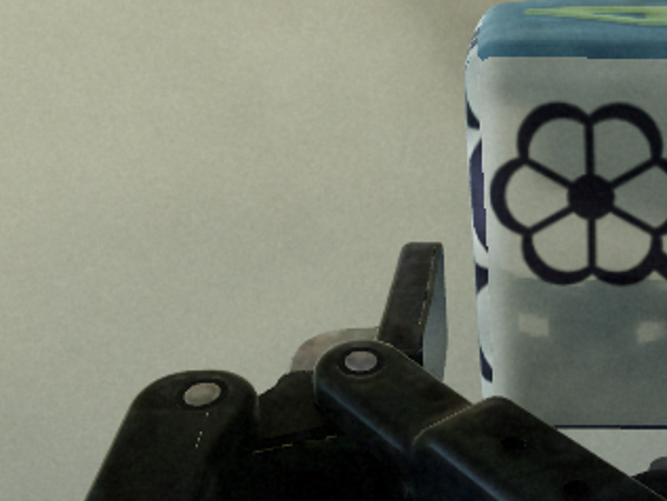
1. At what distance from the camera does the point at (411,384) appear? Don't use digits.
One hundred seven millimetres
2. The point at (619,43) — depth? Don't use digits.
One hundred forty-six millimetres
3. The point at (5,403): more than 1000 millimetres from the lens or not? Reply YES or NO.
NO
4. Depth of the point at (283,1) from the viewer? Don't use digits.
Three hundred ninety-three millimetres
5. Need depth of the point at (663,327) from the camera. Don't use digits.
One hundred fifty-nine millimetres
